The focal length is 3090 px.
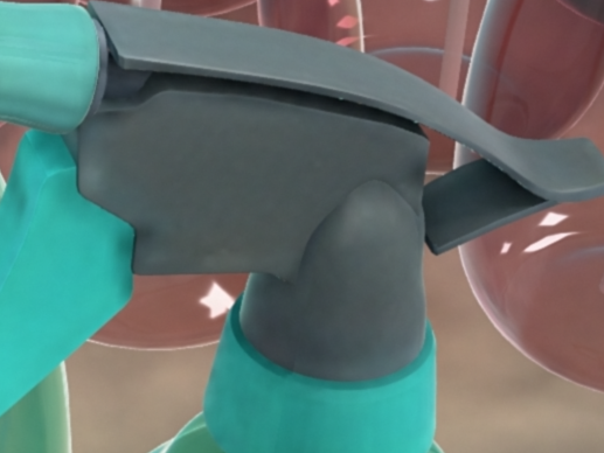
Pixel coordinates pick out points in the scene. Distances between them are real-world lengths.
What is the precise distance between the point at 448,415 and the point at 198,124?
257 millimetres

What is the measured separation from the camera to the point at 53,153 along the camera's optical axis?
1.233ft

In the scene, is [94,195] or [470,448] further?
[470,448]

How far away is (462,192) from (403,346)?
2.2 centimetres

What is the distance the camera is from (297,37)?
0.386 m

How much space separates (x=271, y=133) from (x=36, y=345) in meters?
0.040

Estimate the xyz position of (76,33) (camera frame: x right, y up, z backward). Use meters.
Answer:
(-0.027, 0.023, -0.364)

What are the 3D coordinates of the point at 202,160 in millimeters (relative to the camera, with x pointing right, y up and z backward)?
(-12, 8, -379)

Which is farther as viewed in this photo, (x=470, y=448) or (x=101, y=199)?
(x=470, y=448)

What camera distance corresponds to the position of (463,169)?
409 millimetres

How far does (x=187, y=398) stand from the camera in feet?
2.040

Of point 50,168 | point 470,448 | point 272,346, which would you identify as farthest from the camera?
point 470,448

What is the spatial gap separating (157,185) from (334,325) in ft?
0.109

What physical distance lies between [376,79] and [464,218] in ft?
0.085

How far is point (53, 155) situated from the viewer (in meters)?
0.375

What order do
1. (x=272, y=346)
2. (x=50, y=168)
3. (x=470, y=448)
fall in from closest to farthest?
1. (x=50, y=168)
2. (x=272, y=346)
3. (x=470, y=448)

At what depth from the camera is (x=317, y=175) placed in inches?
15.22

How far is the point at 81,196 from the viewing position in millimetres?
376

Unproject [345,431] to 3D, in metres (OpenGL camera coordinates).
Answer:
(0.006, -0.027, -0.401)

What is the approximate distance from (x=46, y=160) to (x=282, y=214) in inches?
1.26

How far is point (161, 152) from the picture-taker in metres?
0.376

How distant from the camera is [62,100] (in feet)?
1.194

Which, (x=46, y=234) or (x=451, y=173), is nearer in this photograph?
(x=46, y=234)
